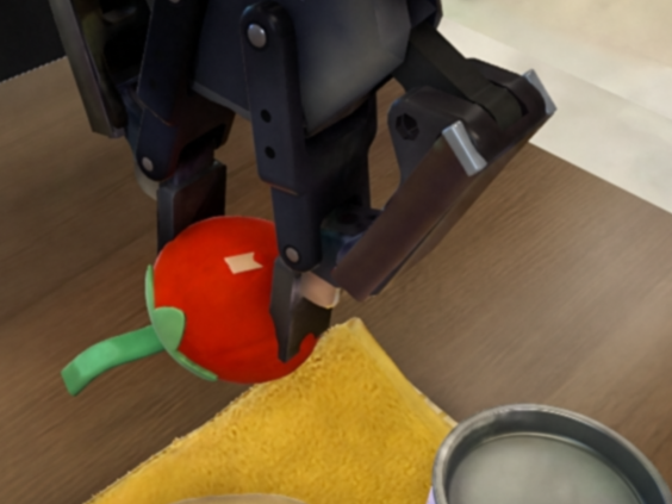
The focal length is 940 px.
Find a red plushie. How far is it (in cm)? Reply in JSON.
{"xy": [222, 255], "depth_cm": 25.7}
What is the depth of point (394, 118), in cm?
19.1
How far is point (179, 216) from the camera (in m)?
0.27
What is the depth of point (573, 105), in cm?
199.1
